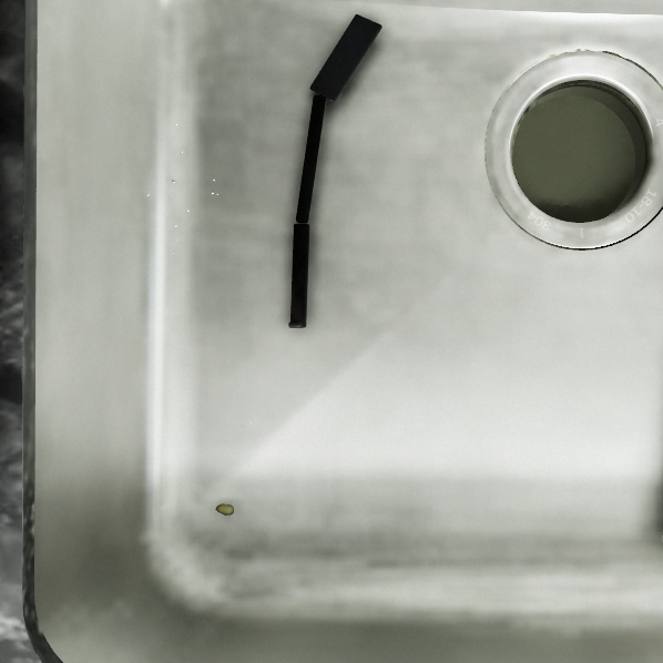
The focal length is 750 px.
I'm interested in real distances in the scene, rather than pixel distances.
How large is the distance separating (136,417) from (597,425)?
0.891 ft

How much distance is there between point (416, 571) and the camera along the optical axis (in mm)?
442

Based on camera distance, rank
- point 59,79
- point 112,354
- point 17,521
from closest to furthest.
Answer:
point 17,521, point 59,79, point 112,354

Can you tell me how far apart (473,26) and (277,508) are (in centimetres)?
30.8

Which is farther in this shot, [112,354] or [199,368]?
[199,368]

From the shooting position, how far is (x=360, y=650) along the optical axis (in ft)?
1.251

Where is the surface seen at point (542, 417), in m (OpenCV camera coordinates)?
(0.127, 0.052, 0.444)

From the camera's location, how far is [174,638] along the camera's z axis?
0.388 metres

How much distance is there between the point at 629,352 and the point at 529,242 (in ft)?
0.292

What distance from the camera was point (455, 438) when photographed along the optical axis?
44.6 cm

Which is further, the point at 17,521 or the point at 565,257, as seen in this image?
the point at 565,257

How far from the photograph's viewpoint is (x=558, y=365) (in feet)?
1.457

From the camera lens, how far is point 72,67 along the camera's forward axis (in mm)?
355

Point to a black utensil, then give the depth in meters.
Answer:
[345,58], 0.442 meters

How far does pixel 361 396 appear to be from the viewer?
1.470 feet

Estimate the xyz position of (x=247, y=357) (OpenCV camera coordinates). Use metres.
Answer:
(-0.050, 0.016, 0.451)

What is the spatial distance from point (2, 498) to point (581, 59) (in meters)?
0.389

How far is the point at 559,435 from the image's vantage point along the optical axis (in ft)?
1.454
